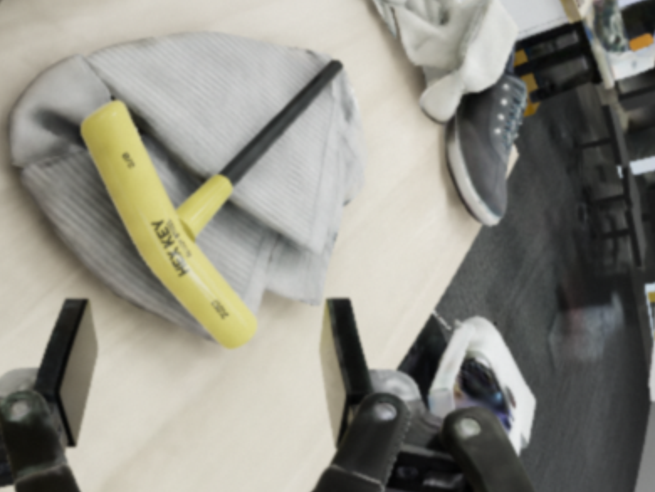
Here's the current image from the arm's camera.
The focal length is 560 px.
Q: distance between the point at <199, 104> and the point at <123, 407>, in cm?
15.2 cm

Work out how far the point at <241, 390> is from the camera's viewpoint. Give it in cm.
30.1 cm

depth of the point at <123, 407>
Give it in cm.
24.4 cm

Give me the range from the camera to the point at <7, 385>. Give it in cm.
11.6 cm

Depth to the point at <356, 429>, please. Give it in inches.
4.5 in

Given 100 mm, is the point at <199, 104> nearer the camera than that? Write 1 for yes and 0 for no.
0

